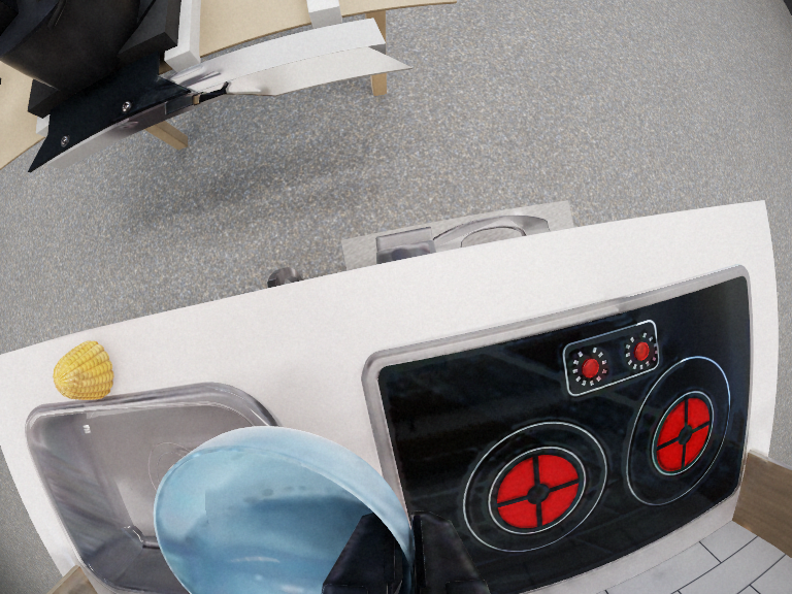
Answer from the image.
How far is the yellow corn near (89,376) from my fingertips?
roughly 214 millimeters
